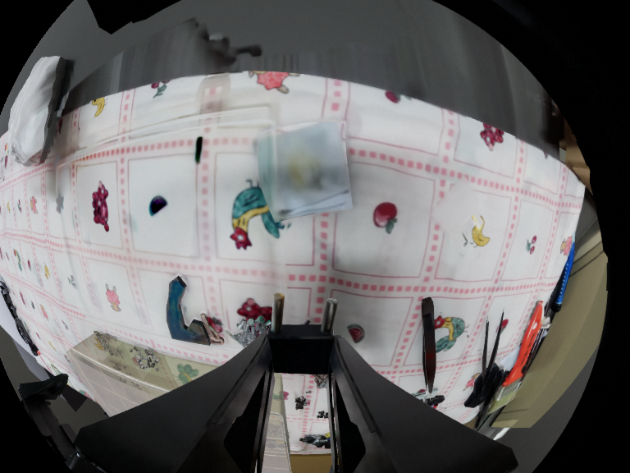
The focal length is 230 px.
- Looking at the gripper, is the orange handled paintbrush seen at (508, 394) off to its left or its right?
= right
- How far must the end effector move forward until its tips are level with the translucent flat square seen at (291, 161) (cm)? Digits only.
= 5.4
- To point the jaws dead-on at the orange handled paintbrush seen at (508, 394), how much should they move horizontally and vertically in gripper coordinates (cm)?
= right by 27.2 / down by 18.9
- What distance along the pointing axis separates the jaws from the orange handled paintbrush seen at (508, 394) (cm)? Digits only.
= 3.9
